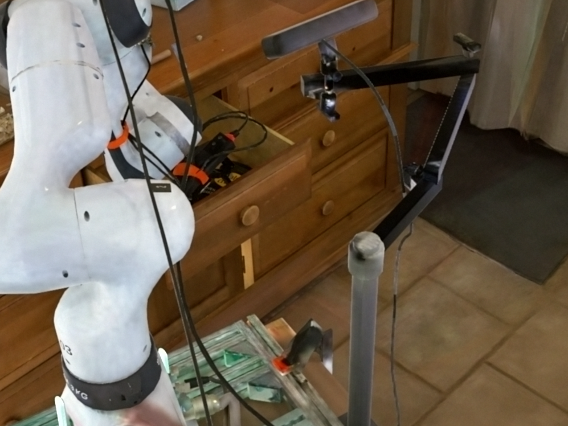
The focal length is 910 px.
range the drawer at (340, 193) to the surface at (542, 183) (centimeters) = 78
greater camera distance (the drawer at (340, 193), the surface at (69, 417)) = drawer at (340, 193)
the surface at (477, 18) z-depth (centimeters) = 298
